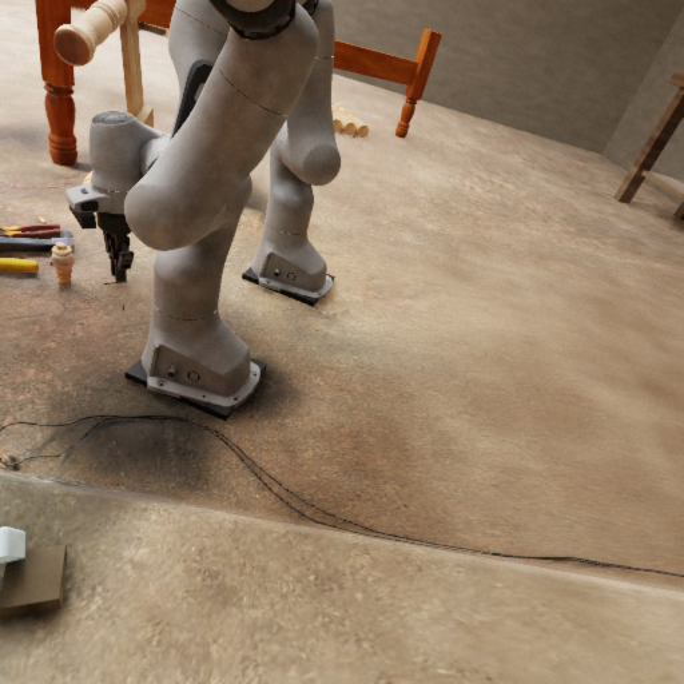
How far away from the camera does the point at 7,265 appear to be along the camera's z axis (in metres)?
1.018

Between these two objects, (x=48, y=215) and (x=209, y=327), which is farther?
(x=48, y=215)

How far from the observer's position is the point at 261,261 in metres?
1.236

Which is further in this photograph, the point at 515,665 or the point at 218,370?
the point at 218,370

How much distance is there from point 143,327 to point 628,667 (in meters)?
0.981

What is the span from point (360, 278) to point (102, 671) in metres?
1.119

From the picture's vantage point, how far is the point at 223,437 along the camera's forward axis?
82.6cm

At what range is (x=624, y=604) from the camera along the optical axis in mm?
703

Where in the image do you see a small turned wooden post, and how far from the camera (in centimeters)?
(66,257), 100.5 centimeters

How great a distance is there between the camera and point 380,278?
1464 mm

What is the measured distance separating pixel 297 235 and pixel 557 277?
1.151 m

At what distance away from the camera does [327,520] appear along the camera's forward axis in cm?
74.2

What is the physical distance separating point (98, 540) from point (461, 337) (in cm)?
98.7

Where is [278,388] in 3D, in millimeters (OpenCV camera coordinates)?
(-127, 92, 965)

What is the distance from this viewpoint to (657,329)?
1710 millimetres

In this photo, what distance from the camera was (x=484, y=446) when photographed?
98.0 centimetres

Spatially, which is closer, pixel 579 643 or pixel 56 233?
pixel 579 643

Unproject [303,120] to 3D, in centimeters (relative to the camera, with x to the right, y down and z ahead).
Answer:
(-8.0, -46.4, 101.7)
